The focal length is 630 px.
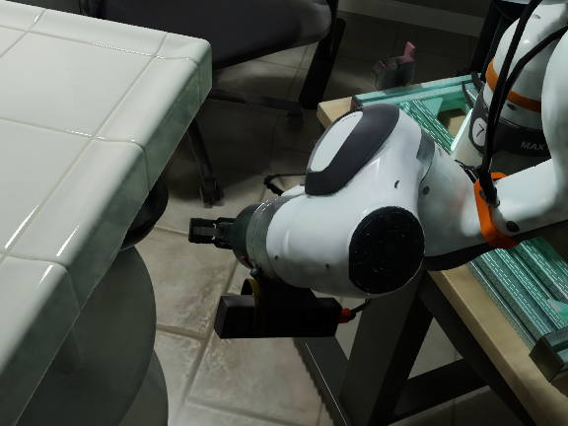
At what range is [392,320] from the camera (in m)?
0.977

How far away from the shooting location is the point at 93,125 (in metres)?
0.625

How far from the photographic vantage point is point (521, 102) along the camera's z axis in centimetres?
68.5

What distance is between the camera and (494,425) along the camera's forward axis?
142.4cm

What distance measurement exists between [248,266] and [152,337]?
0.825 ft

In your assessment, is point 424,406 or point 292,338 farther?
point 292,338

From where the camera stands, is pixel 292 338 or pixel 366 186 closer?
pixel 366 186

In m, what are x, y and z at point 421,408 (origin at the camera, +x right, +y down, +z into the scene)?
(0.290, 0.413, 1.314)

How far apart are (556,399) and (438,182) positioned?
0.311 meters

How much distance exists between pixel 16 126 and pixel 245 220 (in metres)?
0.240

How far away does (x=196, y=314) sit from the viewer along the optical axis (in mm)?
1582

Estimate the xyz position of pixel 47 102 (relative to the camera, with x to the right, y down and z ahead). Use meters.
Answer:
(-0.241, -0.113, 0.646)

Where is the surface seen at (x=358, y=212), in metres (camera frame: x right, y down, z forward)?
(0.057, 0.000, 0.476)

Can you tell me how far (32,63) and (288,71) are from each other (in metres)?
1.740

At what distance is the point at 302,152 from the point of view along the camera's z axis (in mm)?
2045

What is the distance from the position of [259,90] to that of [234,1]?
0.568m

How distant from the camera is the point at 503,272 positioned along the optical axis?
74.6 centimetres

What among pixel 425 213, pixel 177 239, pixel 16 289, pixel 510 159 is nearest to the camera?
pixel 16 289

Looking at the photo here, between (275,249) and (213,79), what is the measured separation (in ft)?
5.986

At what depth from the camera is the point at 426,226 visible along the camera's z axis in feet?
1.810

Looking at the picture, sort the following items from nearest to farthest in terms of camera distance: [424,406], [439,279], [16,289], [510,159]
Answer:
1. [16,289]
2. [510,159]
3. [439,279]
4. [424,406]

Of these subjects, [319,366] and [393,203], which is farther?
[319,366]

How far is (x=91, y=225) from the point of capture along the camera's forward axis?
1.744 feet
